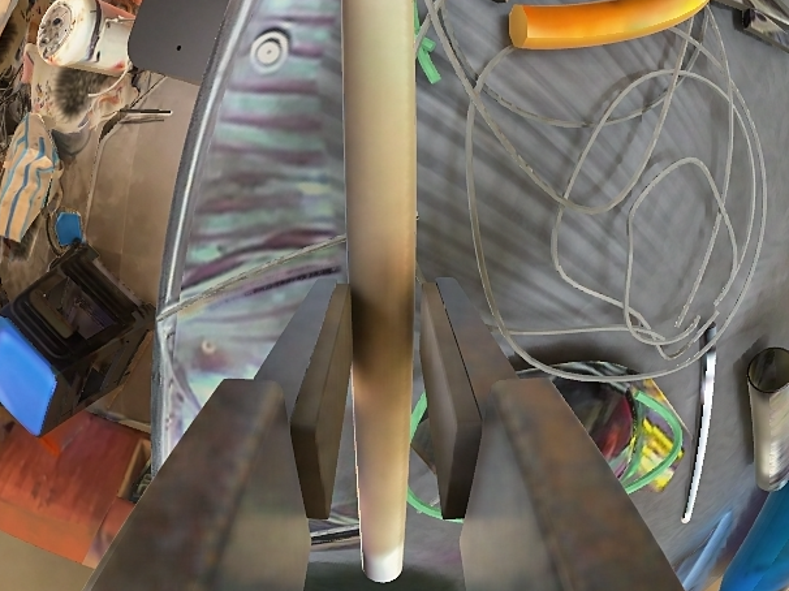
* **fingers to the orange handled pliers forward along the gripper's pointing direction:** 46 mm.
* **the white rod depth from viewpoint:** 190 mm.
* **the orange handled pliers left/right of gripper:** Right.
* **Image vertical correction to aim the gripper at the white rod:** Down.
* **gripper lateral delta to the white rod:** 215 mm right.
